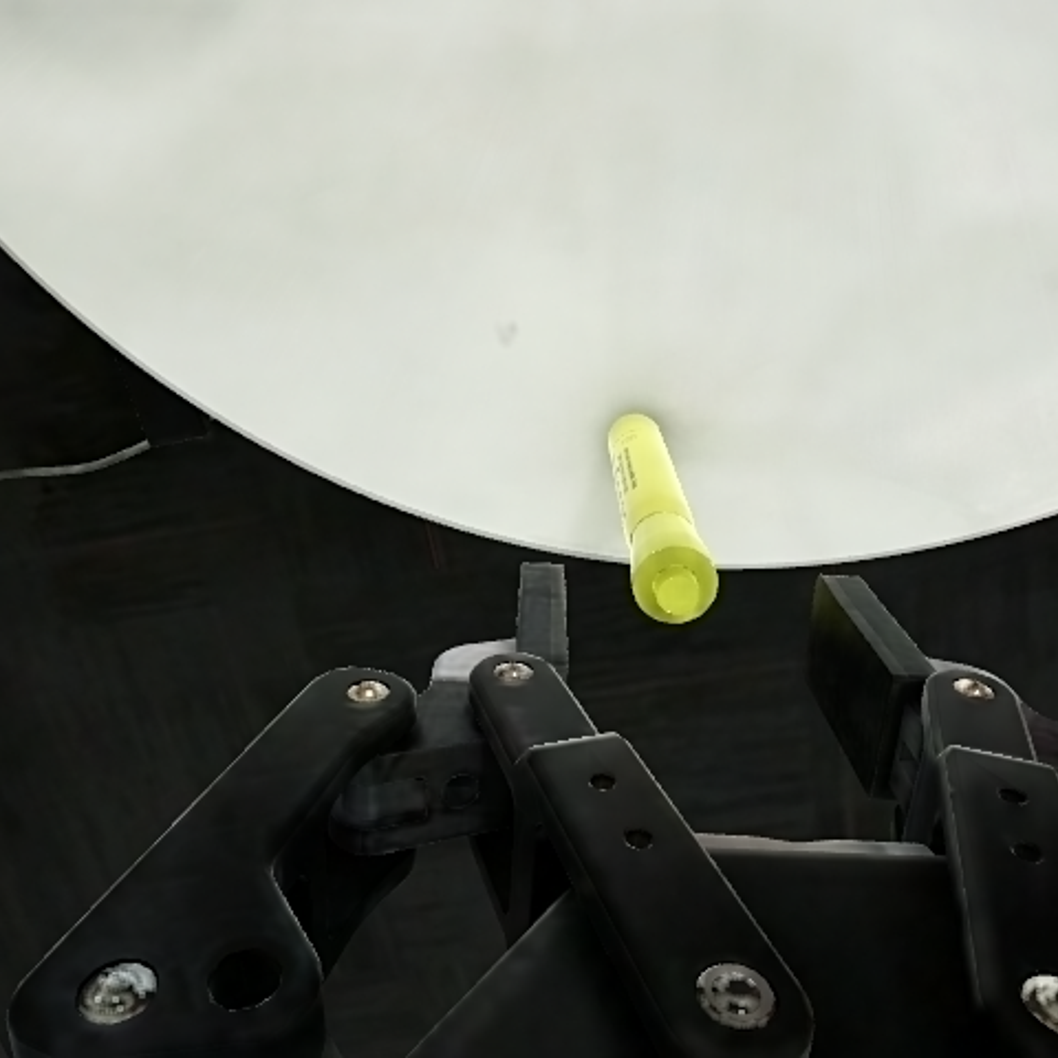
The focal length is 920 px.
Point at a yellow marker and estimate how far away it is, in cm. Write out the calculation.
Location: (635, 474)
Opposite edges: (615, 484), (672, 466)
Size in pixels = sqrt((672 - 615)^2 + (484 - 466)^2) = 60 px
Real size ≈ 1.6 cm
Depth = focal length * real size / size in pixels = 920 * 1.6 / 60 = 24.5 cm
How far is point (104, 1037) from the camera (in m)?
0.069
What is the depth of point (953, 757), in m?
0.102
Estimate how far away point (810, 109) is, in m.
0.266
